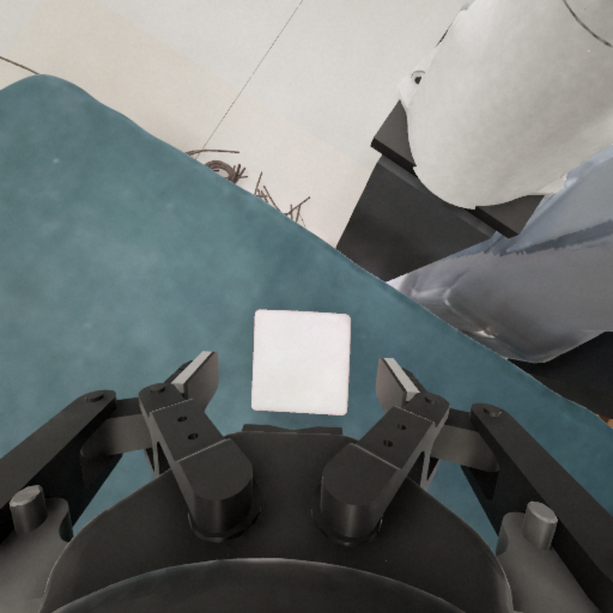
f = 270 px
The range from the camera to pixel <189, 11> is 105 centimetres.
The camera is separated from the pale pink cube block near <304, 357> by 20 centimetres.
Pixel <538, 608> is at a depth of 5 centimetres.
From where the picture was taken, pixel <310, 444> is about 8 centimetres away.
The distance between the lens and pixel <497, 87> is 18 centimetres.
The z-distance from the camera to pixel <431, 72> is 22 centimetres.
Between pixel <8, 514> and pixel <490, 424>, the one that lies farther from the camera is pixel <490, 424>.
